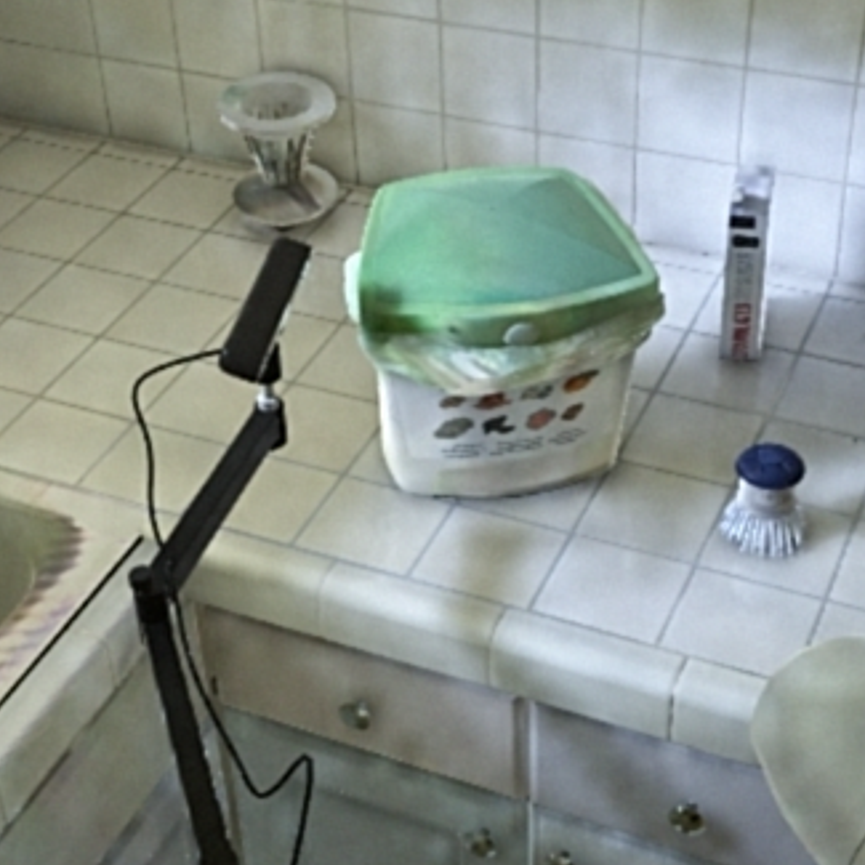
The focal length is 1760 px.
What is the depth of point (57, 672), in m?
1.436
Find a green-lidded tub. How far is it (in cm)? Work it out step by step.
Location: (435, 283)
Edge pixels: (479, 168), (544, 491)
Size in pixels = √((544 − 479)² + (491 − 168)²) = 329 px
Real size ≈ 29.5 cm
Distance = focal length × real size ÷ size in pixels = 1760 × 29.5 ÷ 329 = 157.8 cm
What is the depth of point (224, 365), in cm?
130.0
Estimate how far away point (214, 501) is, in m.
1.325
